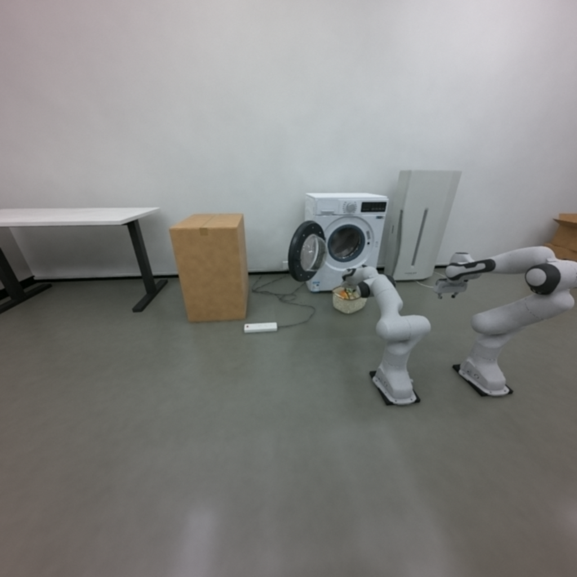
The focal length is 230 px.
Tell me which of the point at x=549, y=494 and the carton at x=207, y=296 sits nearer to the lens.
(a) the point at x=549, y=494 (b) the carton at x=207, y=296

a

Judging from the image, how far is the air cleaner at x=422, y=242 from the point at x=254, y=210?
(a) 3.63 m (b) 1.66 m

b

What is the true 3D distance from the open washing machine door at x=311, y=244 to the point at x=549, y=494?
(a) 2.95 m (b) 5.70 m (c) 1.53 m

c

